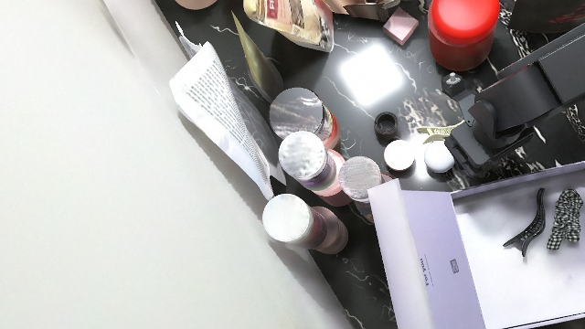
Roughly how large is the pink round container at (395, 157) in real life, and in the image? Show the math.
True span ≈ 5.0 cm
Edges: (383, 155), (414, 155)
Apparent span = 414 − 383 = 31 px
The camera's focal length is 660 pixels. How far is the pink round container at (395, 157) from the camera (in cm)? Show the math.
Depth = focal length × true span / apparent span = 660 × 5.0 / 31 = 106.5 cm
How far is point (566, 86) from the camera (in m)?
0.760
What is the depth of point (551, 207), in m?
1.049
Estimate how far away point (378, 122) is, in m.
1.119
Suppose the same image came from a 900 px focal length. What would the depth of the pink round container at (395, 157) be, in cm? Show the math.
Depth = focal length × true span / apparent span = 900 × 5.0 / 31 = 145.2 cm
